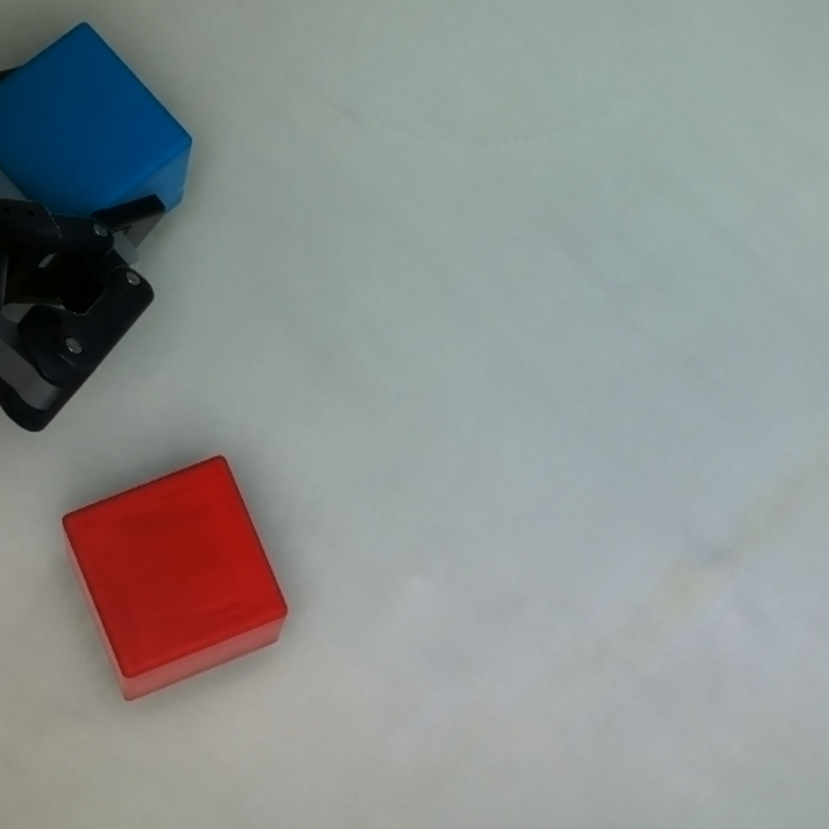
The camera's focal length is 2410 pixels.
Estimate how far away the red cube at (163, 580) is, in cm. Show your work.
Actual size ~ 5.3 cm
Edges: (88, 611), (260, 542)
Size in the image = sqrt((260 - 88)**2 + (611 - 542)**2) = 185 px
Distance from the camera = focal length * actual size / size in the image = 2410 * 5.3 / 185 = 69.0 cm
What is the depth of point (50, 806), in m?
0.703
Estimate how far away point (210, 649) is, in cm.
67.9
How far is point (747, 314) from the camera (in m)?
0.768
